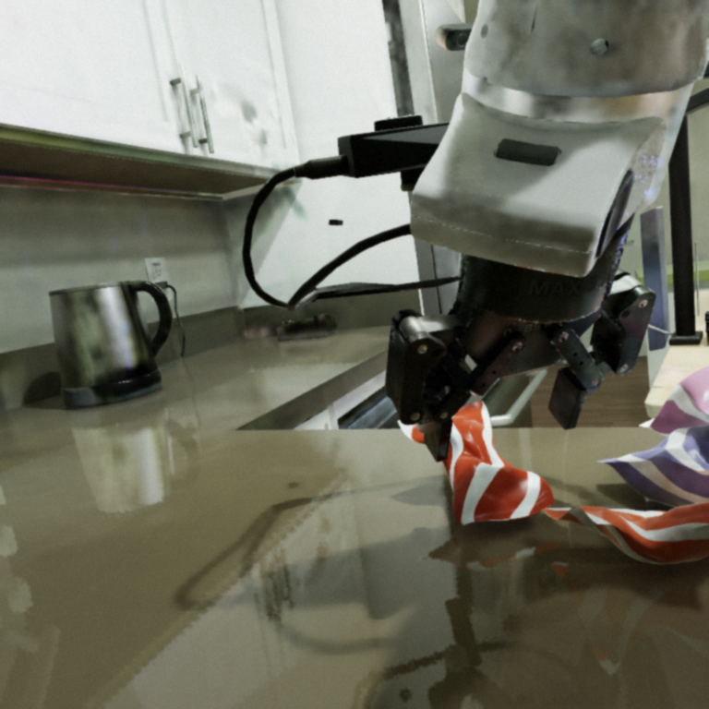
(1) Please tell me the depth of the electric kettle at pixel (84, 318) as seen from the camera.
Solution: 944mm
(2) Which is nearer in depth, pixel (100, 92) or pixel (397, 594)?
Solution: pixel (397, 594)
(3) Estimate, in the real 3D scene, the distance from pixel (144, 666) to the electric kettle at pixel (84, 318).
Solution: 794mm
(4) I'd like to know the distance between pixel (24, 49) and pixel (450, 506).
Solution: 911mm
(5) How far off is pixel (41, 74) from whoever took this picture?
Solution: 858mm
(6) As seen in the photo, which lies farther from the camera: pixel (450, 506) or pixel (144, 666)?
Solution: pixel (450, 506)
